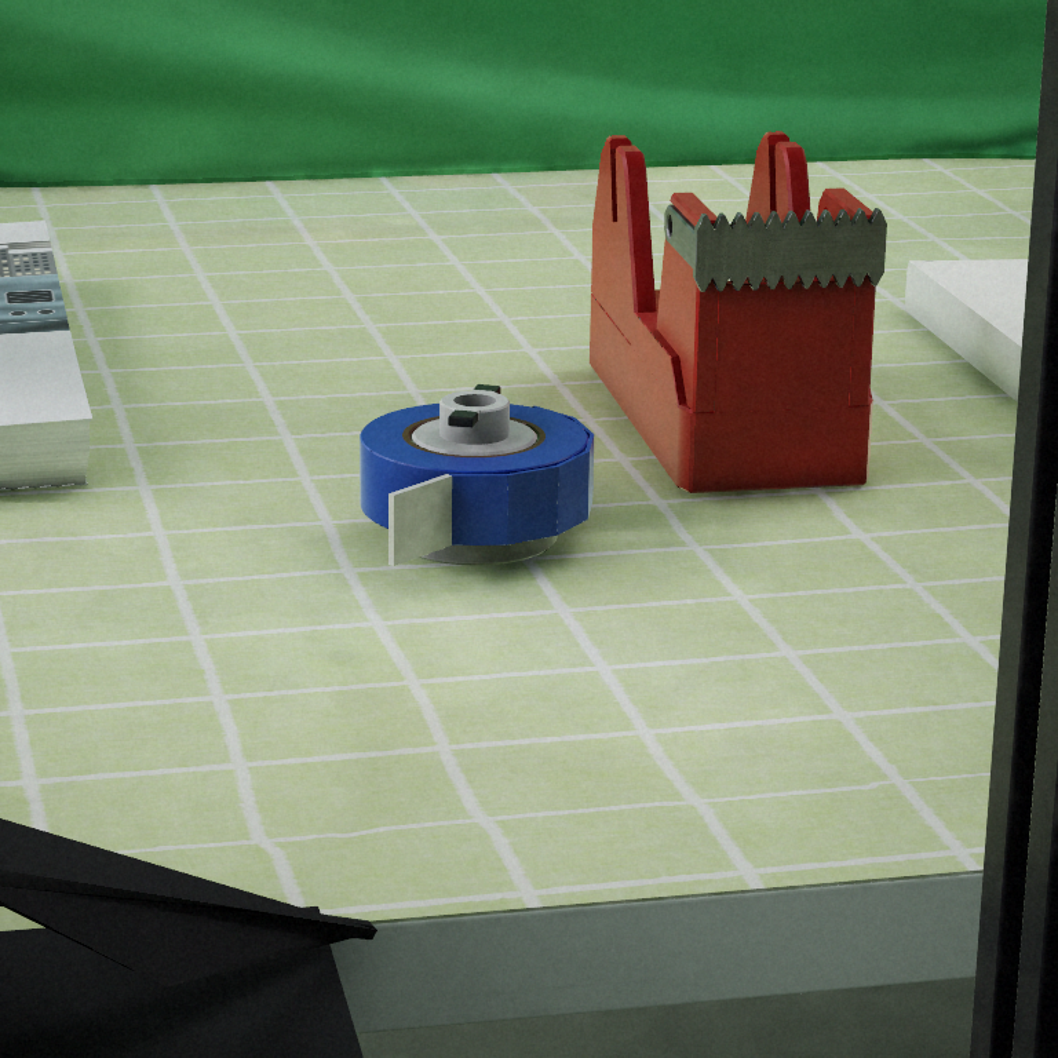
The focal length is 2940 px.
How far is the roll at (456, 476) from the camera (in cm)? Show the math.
True size ≈ 6.4 cm
Endpoints: (359, 494), (593, 451)
Apparent size = √((593 − 359)² + (494 − 451)²) = 238 px
Distance = focal length × true size ÷ apparent size = 2940 × 6.4 ÷ 238 = 79.1 cm
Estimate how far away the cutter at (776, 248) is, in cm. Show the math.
True size ≈ 6.0 cm
Endpoints: (673, 247), (885, 251)
Apparent size = √((885 − 673)² + (251 − 247)²) = 212 px
Distance = focal length × true size ÷ apparent size = 2940 × 6.0 ÷ 212 = 83.2 cm
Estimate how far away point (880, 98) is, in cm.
127.0
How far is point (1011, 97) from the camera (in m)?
1.279
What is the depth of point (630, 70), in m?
1.246
